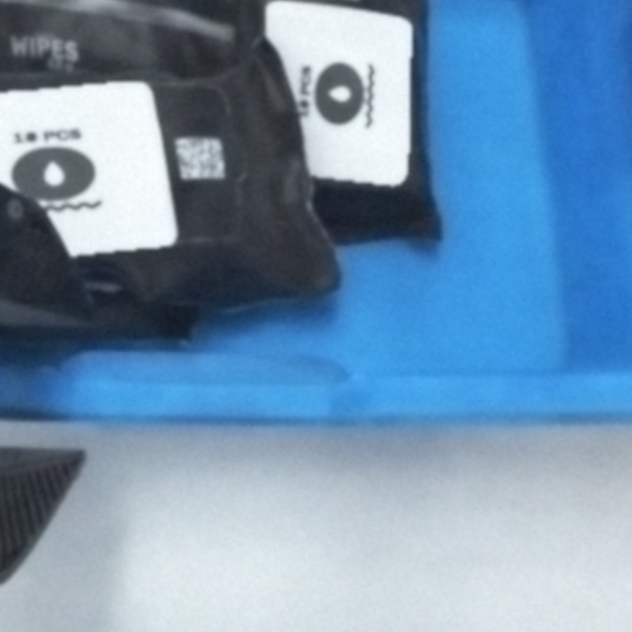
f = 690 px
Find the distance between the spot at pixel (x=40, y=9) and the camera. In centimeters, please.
25.4
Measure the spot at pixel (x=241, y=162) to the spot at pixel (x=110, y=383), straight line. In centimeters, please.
9.0
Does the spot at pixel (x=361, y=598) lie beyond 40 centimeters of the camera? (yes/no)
no
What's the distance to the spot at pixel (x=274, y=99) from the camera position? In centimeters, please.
24.0
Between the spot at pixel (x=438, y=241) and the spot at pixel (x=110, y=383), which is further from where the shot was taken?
spot at pixel (x=438, y=241)
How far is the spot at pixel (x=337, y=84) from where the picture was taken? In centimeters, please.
25.4
